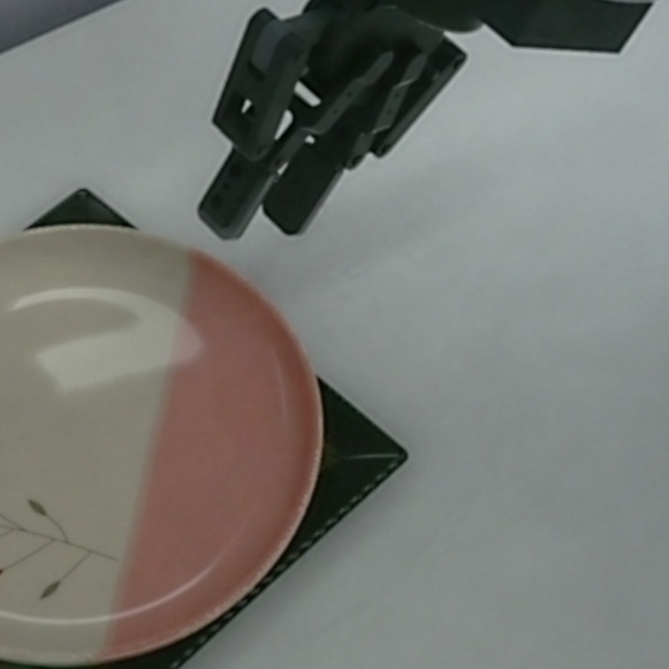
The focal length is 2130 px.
How far is the point at 288,169 from where the picture was taken? Answer: roughly 91.8 cm
Estimate, in the real 3D scene, the distance from the point at 610,8 to the point at 560,613. Answer: roughly 25.4 cm
How far does the camera sit from the point at 183,651? Answer: roughly 85.6 cm
Estimate the camera's range to the point at 53,523. Answer: roughly 88.7 cm
How far from the point at 53,523 is the point at 529,652? Answer: roughly 20.4 cm
From the camera, how far is the point at 560,613? Answer: roughly 89.9 cm
